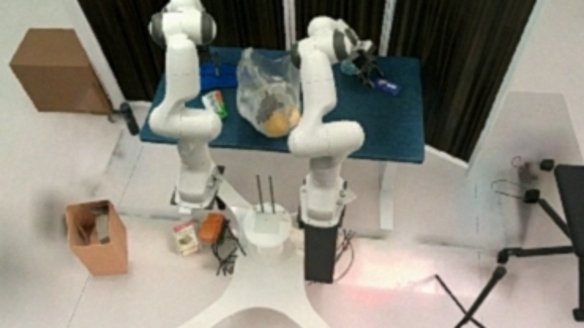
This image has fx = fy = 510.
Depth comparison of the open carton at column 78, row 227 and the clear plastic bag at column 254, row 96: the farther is the open carton.
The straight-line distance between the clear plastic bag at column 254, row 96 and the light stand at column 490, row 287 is 1.1 m.
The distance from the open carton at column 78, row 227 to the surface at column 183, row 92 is 1.3 m.
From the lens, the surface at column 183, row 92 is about 1.7 m away.
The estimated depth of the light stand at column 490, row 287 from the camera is 1.9 m.
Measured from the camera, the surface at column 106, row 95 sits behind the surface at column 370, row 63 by 0.9 m.
